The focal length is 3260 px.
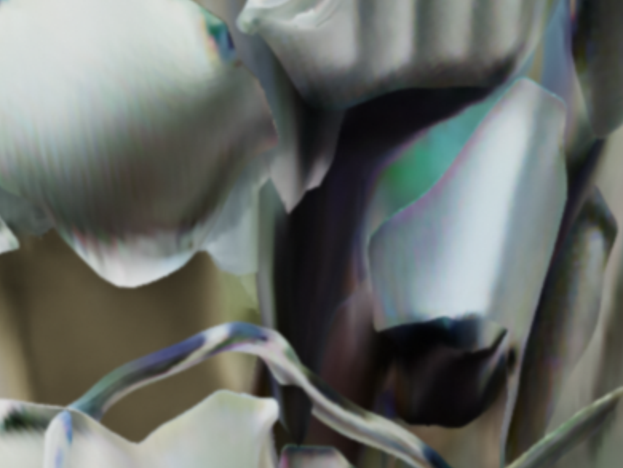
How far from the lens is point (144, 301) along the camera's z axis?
3.593 ft

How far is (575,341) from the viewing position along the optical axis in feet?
3.96

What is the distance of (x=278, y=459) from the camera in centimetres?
110.3

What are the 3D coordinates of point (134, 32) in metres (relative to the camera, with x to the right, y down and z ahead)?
(-0.059, -0.067, 1.087)

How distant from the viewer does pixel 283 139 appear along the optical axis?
1.10 metres

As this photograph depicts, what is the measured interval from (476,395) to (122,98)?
18.8 centimetres

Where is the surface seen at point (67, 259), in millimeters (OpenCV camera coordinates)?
(-82, 9, 1102)

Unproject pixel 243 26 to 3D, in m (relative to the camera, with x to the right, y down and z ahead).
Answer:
(-0.023, -0.069, 1.089)

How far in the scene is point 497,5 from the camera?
44.78 inches

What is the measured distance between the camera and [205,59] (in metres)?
1.07

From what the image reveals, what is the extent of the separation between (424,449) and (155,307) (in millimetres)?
108

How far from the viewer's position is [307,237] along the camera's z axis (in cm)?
112.7

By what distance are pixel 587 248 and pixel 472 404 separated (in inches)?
3.14

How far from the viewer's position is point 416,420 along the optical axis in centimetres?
116.4

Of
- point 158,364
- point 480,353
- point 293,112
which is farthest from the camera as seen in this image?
point 480,353

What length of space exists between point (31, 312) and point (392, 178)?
0.504 feet

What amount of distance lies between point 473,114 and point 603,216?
0.08 meters

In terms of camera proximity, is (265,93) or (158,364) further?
(265,93)

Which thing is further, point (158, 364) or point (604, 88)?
point (604, 88)

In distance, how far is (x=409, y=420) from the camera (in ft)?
3.81

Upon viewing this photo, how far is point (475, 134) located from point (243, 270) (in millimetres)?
126

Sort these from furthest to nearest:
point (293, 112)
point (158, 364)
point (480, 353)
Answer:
point (480, 353) → point (293, 112) → point (158, 364)
